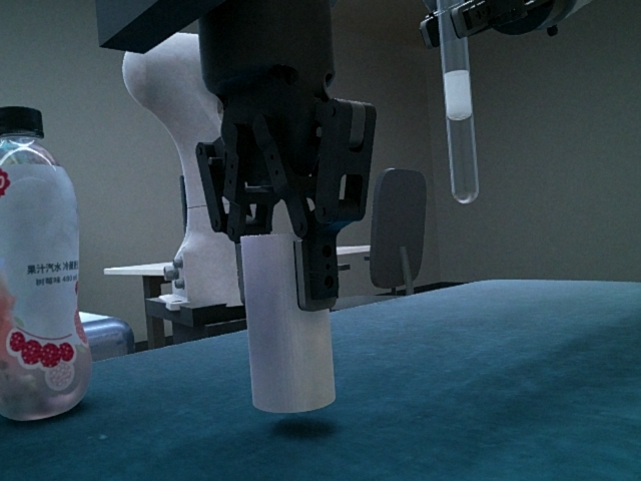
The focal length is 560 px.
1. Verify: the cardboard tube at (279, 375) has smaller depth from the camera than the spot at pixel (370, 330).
yes
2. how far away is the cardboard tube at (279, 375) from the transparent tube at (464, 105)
~257 mm
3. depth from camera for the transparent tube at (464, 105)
~431 mm
